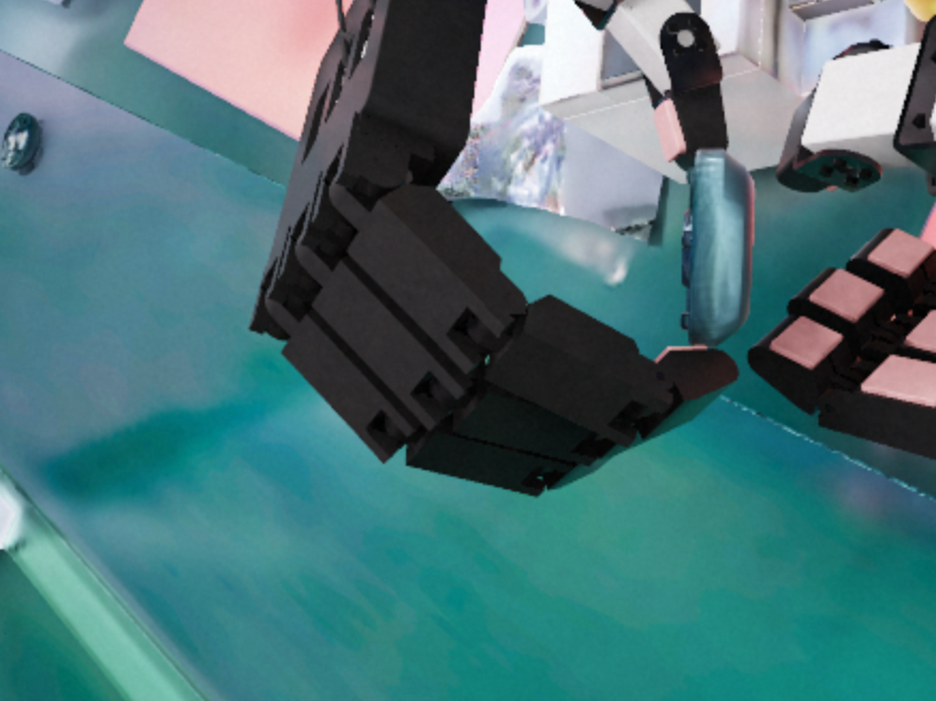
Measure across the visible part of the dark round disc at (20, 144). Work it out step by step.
True size ≈ 7.0 cm
Endpoints: (12, 170), (31, 113)
Size in the image = √((31 - 12)² + (170 - 113)²) = 60 px
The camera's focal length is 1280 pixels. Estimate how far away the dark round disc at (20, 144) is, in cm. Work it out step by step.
Distance from the camera = focal length × true size / size in the image = 1280 × 7.0 / 60 = 149.3 cm
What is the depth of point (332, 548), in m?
0.974
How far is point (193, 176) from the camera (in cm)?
124.4
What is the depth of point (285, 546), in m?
1.013
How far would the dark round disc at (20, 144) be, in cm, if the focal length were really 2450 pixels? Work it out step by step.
Distance from the camera = focal length × true size / size in the image = 2450 × 7.0 / 60 = 285.8 cm
